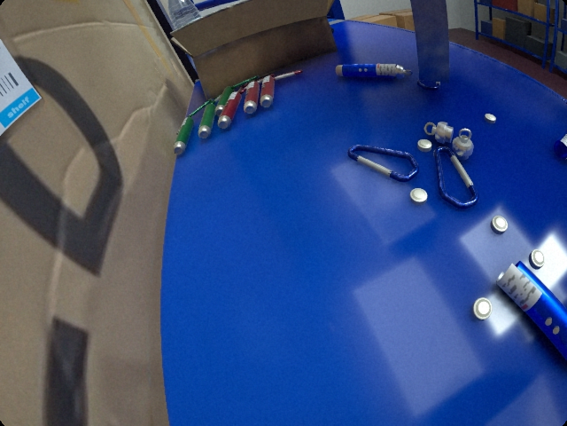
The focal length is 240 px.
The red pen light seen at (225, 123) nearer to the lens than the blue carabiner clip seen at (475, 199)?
No.
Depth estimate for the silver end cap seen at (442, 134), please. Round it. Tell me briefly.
Estimated at 11 cm.
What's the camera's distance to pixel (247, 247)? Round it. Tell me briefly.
Pixel (247, 247) sits about 12 cm away.
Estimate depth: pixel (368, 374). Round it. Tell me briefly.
That's 7 cm.
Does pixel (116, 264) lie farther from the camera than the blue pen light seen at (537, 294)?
Yes.
